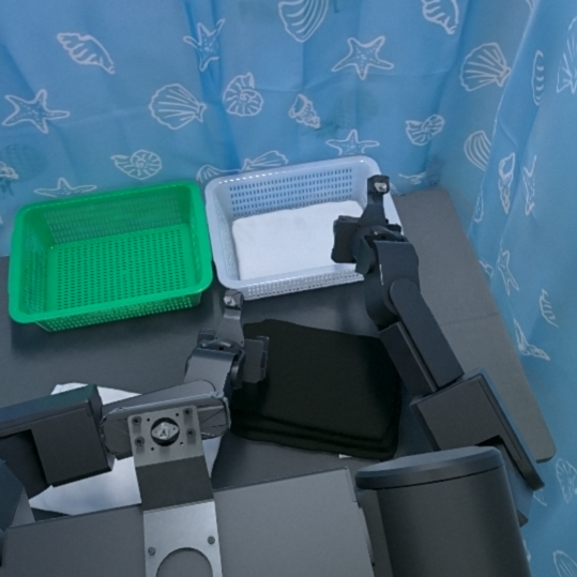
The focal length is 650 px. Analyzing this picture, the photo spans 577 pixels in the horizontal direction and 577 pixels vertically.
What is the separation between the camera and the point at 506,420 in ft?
2.646

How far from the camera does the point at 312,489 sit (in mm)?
483

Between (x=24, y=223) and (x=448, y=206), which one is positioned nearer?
(x=24, y=223)

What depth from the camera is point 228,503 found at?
0.479m

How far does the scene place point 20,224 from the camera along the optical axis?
3.979 feet

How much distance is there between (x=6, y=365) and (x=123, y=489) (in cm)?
34.7

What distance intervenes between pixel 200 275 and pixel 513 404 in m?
0.590

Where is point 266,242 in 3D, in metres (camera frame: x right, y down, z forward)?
(-0.045, -0.091, 1.276)

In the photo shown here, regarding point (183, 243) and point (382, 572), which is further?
point (183, 243)

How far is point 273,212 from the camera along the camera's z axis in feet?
4.307

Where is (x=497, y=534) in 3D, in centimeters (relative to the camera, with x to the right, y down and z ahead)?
(15.1, 17.9, 47.0)

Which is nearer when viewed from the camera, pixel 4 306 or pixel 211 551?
pixel 211 551

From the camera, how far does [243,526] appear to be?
0.470 metres

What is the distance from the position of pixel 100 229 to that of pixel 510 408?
0.848 meters

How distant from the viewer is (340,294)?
1.232 m

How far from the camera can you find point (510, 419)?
83.8cm

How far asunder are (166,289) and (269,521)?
2.693 ft
